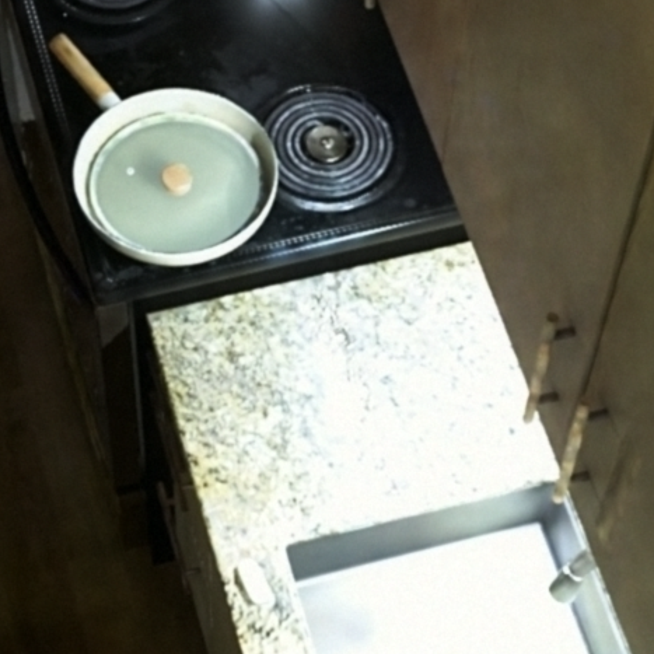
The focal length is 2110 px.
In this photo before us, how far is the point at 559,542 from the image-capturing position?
9.617 ft

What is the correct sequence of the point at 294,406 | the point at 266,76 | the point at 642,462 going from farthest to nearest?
the point at 266,76
the point at 294,406
the point at 642,462

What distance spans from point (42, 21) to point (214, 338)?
58.6 cm

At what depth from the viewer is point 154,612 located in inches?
143.96

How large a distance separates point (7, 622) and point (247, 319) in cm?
94.3

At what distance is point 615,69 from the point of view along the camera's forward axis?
5.795 ft

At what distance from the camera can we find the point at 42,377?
389.1cm

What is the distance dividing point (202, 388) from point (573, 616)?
59.8 centimetres

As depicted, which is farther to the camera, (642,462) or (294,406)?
(294,406)

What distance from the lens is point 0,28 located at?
413.5 cm

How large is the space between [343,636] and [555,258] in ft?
3.227

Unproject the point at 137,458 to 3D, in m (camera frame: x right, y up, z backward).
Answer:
(-0.302, -0.210, -3.367)

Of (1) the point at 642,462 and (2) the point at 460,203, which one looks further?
(2) the point at 460,203

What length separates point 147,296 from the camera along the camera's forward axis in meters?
2.950

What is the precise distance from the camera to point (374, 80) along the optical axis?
10.286ft

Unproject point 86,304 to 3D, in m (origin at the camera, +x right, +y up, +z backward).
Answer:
(-0.342, 0.032, -2.992)

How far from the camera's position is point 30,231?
13.314 ft
